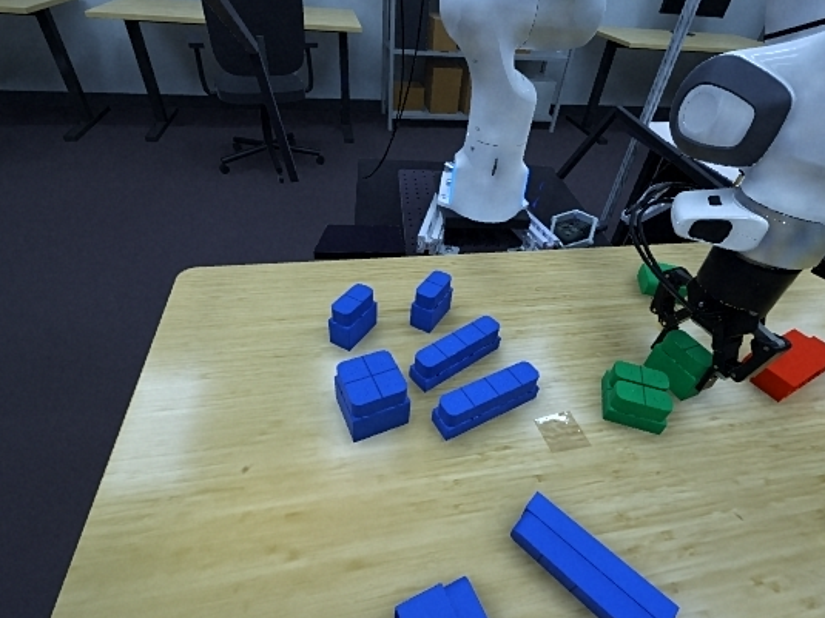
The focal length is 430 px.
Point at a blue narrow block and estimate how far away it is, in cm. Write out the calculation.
Pixel: (636, 597)
Opposite edges: (574, 596), (611, 551)
Apparent span = √((611 − 574)² + (596 − 551)²) = 58 px
Actual span ≈ 4.7 cm
Distance from the camera = focal length × actual span / apparent span = 430 × 4.7 / 58 = 34.8 cm
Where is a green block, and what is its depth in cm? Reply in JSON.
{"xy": [694, 361], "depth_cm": 49.0}
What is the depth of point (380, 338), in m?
0.559
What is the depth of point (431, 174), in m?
1.125
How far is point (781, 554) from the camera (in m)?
0.390
